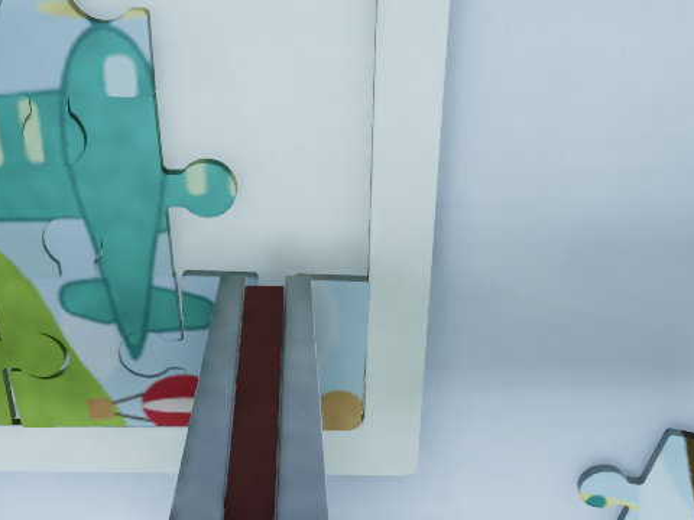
(1) Is it the case that the spot at column 359, row 110 lies farther from the camera than the spot at column 256, row 435? Answer in JSON.
Solution: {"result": true}
(2) What's the spatial distance between the spot at column 359, row 110 and the spot at column 12, row 334 (cm)? Answer in JSON.
Solution: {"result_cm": 6.4}
(3) depth from camera for the spot at column 408, row 312
I need it in cm. Answer in JSON.
Solution: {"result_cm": 12.9}
(4) I'd like to know the distance between the spot at column 408, row 312 and the spot at column 256, row 276. I need it in cm. Answer in JSON.
Solution: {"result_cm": 2.4}
(5) How far back from the lens is the spot at column 12, row 334 (cm)? Answer in JSON.
Solution: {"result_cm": 12.9}
(6) Give an estimate of the distance between the spot at column 110, row 77 and the spot at column 256, row 435. I need it in cm. Answer in JSON.
Solution: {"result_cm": 5.1}
(7) Tell me the distance from the viewpoint to the spot at column 256, row 276. I need it in cm. Answer in JSON.
Solution: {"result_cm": 12.6}
